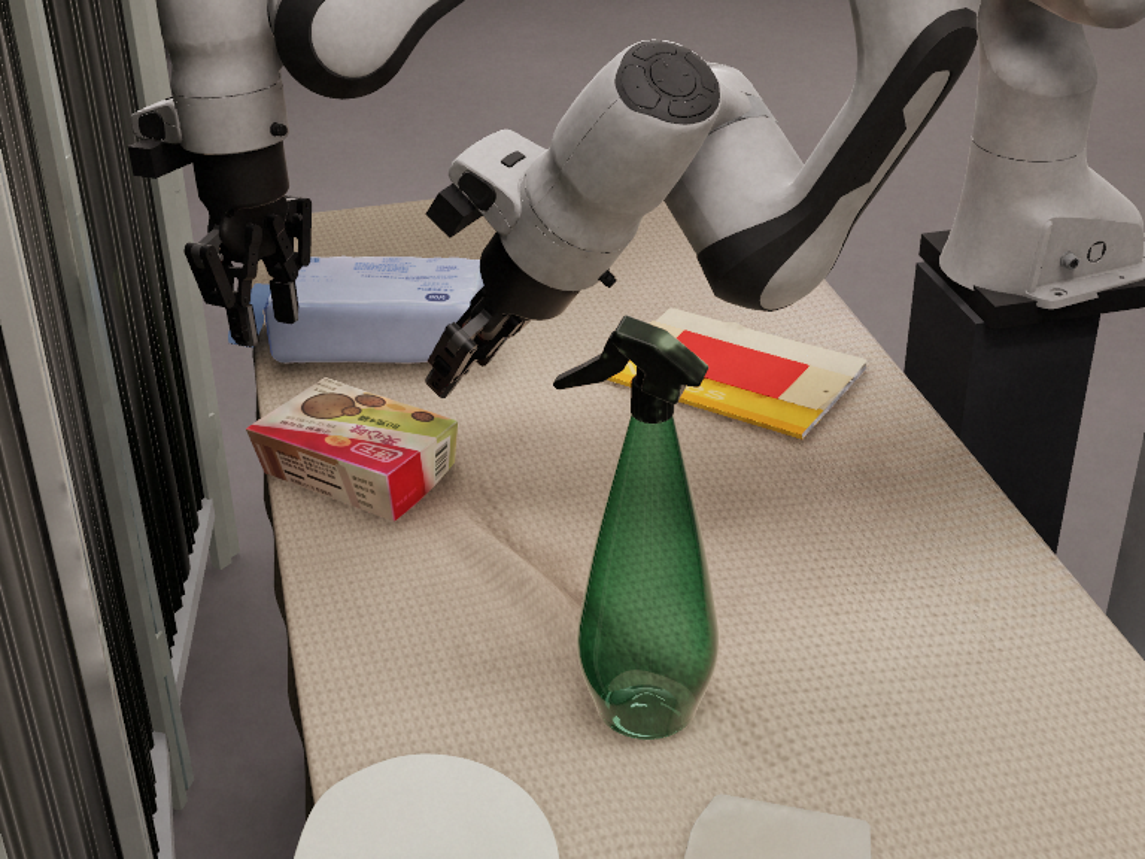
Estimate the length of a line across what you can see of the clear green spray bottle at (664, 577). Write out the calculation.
True span ≈ 8.1 cm
Edge pixels: (587, 577), (709, 577)
Apparent span = 709 - 587 = 122 px
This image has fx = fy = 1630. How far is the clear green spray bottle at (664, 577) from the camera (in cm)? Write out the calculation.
Depth = focal length * true span / apparent span = 1630 * 8.1 / 122 = 108.2 cm
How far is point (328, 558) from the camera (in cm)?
130.8
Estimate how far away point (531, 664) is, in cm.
119.7
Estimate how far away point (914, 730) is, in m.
1.135
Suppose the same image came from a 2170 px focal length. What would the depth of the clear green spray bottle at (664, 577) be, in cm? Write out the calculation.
Depth = focal length * true span / apparent span = 2170 * 8.1 / 122 = 144.1 cm
